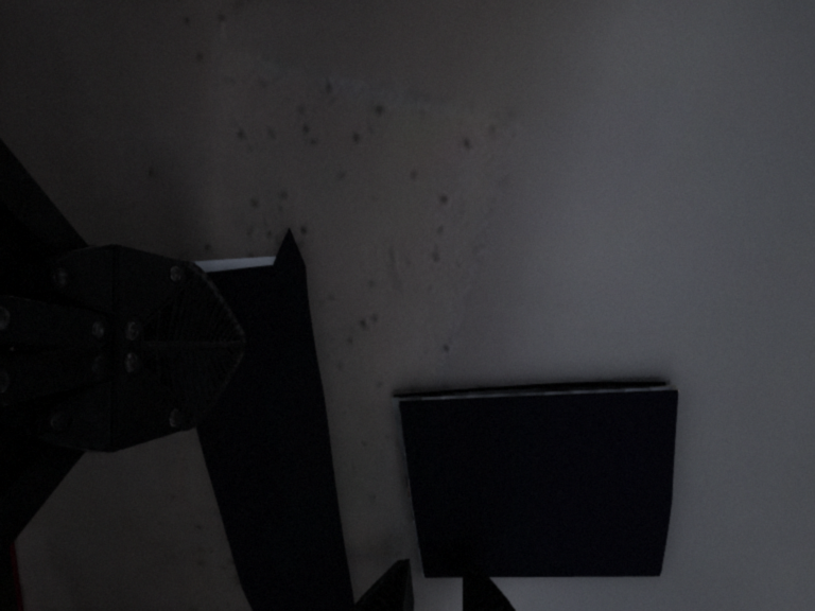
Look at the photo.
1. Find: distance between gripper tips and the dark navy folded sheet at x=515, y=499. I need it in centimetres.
13.5 cm.
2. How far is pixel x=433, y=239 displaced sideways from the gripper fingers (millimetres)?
Right: 78 mm.
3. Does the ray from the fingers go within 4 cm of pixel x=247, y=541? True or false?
False.
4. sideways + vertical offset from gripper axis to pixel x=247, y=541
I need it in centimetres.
Left: 1.5 cm, down: 9.4 cm.
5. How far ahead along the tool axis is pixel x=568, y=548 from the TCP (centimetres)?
6.4 cm.
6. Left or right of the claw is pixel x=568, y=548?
Right.
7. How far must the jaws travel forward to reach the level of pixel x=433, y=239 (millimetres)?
11 mm.
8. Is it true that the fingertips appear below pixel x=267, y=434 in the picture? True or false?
False.
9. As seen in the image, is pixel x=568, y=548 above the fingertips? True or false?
False.
